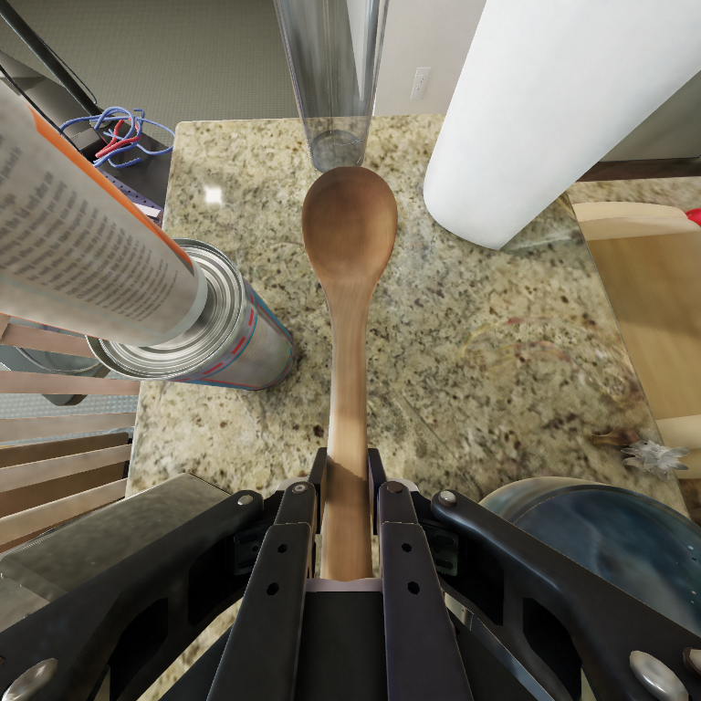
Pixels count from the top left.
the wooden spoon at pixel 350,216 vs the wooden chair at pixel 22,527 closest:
wooden spoon
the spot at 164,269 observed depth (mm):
77
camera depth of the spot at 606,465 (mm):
197
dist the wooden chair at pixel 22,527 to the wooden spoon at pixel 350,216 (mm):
421
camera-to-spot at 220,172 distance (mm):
264
